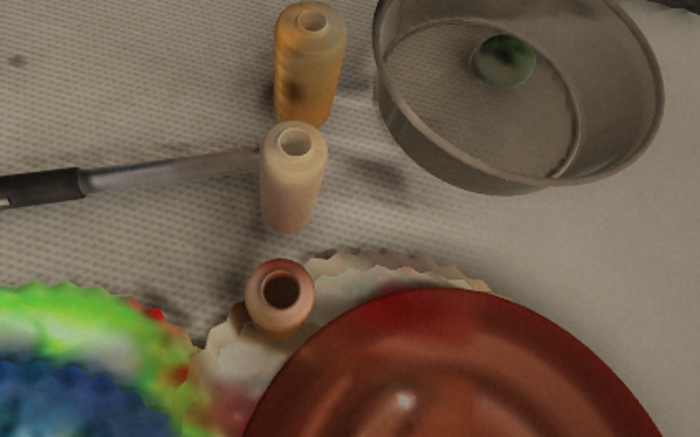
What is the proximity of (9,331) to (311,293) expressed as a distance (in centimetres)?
11.4

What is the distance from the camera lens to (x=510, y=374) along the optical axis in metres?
0.157

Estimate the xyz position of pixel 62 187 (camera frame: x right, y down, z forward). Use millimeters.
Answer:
(-111, -12, 146)

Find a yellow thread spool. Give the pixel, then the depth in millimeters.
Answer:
[323,47], 134 millimeters

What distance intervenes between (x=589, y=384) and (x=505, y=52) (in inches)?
5.53

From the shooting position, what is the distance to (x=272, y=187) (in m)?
0.125

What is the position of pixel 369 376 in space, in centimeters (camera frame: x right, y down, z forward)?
(0.4, 5.3, 14.7)

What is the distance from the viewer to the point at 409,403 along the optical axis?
149mm

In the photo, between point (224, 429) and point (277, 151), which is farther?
point (224, 429)

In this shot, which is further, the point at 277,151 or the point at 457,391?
the point at 457,391

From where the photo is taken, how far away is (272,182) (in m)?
0.122

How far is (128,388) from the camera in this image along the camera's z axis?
0.138m

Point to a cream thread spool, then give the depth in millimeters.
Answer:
(293, 168), 116 millimeters

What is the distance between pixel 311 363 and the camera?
136 mm

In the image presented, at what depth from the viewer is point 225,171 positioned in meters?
0.164

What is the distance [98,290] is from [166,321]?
0.028 m

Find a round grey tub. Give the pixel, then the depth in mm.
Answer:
(584,57), 211 mm

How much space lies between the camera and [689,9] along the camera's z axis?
255mm

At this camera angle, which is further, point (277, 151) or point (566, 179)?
point (566, 179)

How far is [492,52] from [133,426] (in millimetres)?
211

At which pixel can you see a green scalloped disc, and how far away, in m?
(62,312), 0.141 m
